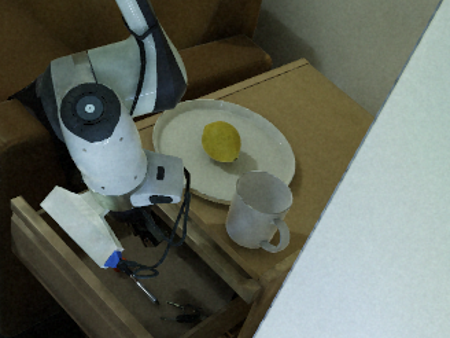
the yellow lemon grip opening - 6.8 cm
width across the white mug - 8.9 cm
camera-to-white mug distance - 101.9 cm
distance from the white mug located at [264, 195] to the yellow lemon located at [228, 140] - 12.6 cm
